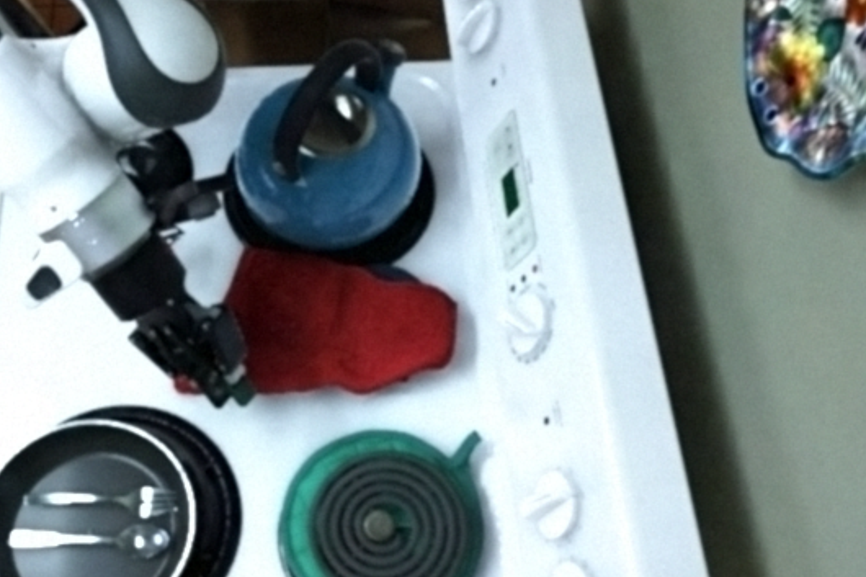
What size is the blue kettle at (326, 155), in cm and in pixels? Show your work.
Real size ≈ 18.8 cm
Opposite edges: (313, 67), (341, 246)
Size in the image = √((341 − 313)² + (246 − 67)²) = 181 px
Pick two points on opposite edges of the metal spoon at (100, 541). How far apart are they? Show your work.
Real size ≈ 15.3 cm
Opposite edges: (9, 541), (168, 541)
Size in the image = 168 − 9 = 159 px
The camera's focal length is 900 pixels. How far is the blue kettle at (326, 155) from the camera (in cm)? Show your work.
Depth = focal length × real size ÷ size in the image = 900 × 18.8 ÷ 181 = 93.5 cm
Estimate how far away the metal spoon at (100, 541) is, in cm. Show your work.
Depth = focal length × real size ÷ size in the image = 900 × 15.3 ÷ 159 = 86.6 cm
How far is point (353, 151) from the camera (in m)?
0.919
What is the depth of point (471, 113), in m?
0.914
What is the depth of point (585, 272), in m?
0.719
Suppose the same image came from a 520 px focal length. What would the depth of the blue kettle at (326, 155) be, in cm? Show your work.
Depth = focal length × real size ÷ size in the image = 520 × 18.8 ÷ 181 = 54.0 cm
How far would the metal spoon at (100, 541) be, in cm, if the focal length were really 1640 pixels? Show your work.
Depth = focal length × real size ÷ size in the image = 1640 × 15.3 ÷ 159 = 157.8 cm
